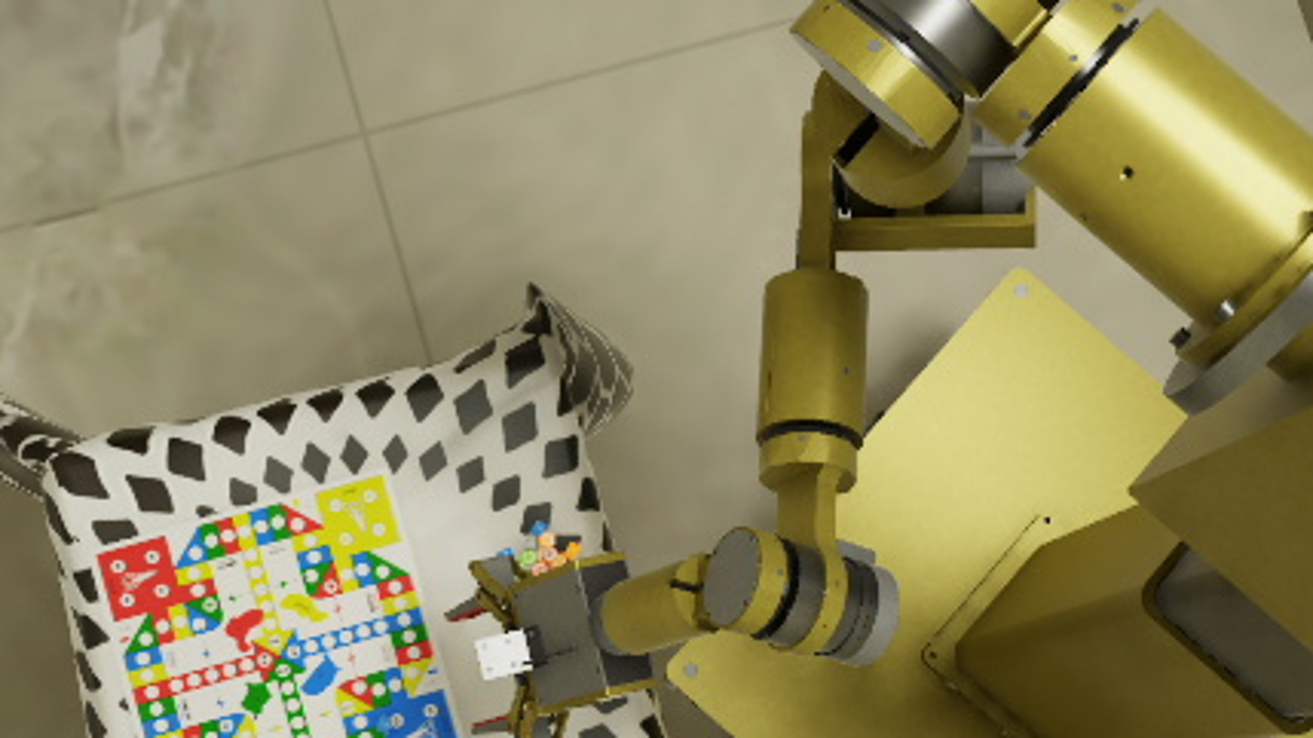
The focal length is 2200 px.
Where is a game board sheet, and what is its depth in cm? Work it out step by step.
Position in the image: (276, 718)
Edge pixels: (134, 722), (437, 637)
Size in pixels = √((437 - 134)² + (722 - 637)²) = 315 px
True size ≈ 24.0 cm
Distance from the camera = focal length × true size / size in pixels = 2200 × 24.0 / 315 = 167.6 cm
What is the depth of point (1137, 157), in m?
1.035
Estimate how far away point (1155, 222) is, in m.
1.045
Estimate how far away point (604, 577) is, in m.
1.429
